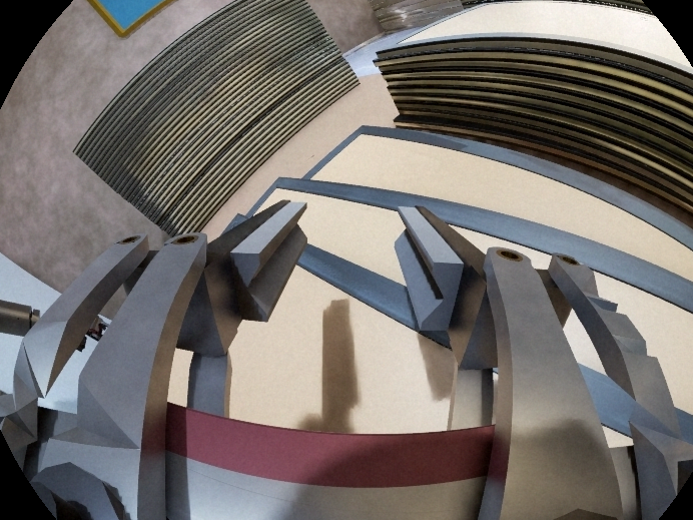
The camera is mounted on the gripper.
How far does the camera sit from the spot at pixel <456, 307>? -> approx. 6.1 centimeters
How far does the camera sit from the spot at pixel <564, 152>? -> approx. 18.2 centimeters
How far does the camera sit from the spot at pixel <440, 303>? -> approx. 6.3 centimeters
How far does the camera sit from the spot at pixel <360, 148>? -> approx. 30.5 centimeters
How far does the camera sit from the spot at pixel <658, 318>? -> approx. 6.3 centimeters
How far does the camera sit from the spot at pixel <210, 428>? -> approx. 1.9 centimeters
